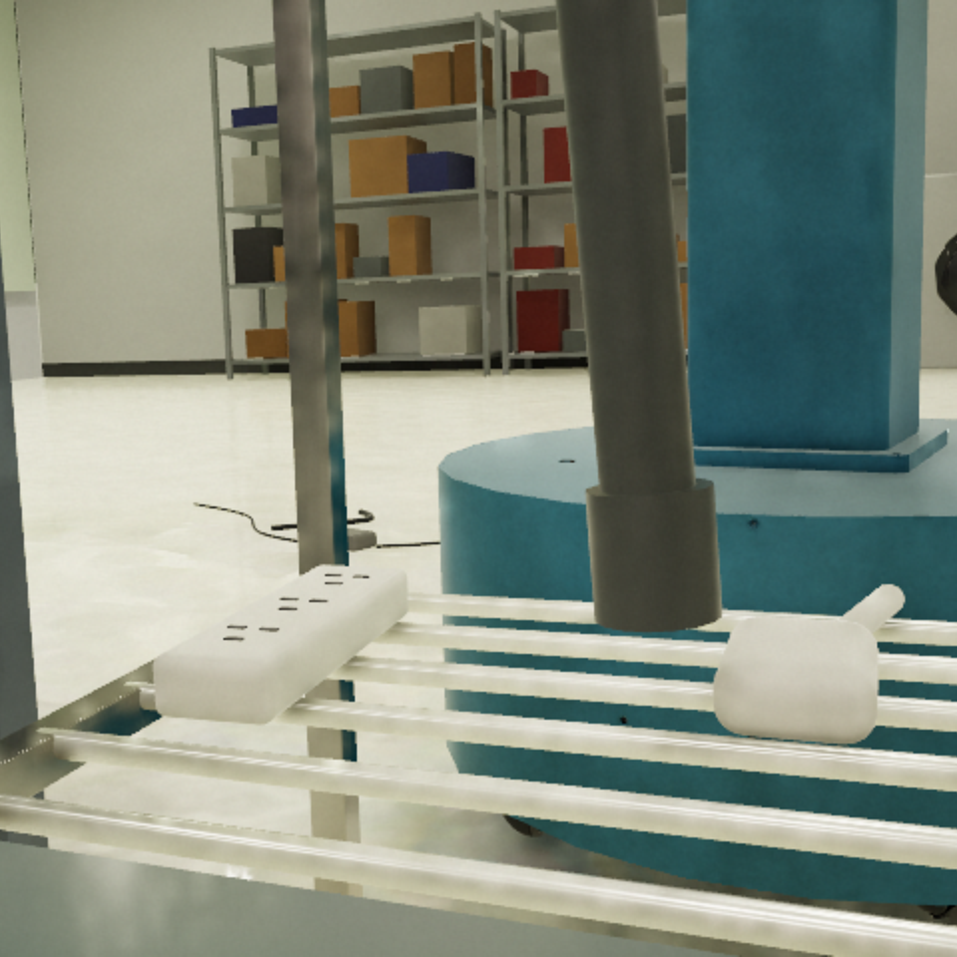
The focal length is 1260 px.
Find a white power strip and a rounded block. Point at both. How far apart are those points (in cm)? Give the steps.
White power strip: at (292, 619), depth ≈ 58.3 cm
Rounded block: at (788, 680), depth ≈ 47.5 cm
Difference across the image ≈ 19.3 cm
Depth difference = 58.3 − 47.5 = 10.8 cm
Total distance = √(difference across the image² + depth difference²) = √(19.3² + 10.8²) = 22.1 cm
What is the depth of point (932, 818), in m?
0.712
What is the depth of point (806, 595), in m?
0.709
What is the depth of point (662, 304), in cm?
45.1
